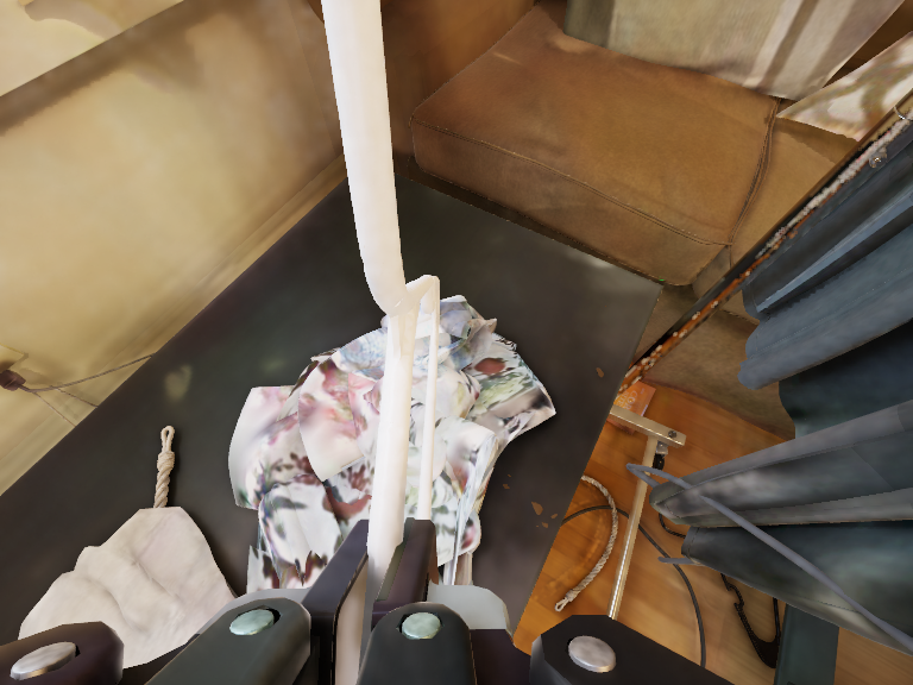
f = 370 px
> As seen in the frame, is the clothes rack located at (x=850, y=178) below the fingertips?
No.
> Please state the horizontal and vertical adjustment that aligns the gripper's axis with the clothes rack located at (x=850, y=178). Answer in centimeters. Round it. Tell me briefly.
You'd move 31 cm to the right and 20 cm up.
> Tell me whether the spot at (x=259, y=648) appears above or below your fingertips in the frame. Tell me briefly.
The spot at (x=259, y=648) appears below the fingertips in the frame.
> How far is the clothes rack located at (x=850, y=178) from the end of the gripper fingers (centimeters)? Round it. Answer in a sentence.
The gap from the gripper tips to the clothes rack located at (x=850, y=178) is around 40 cm.
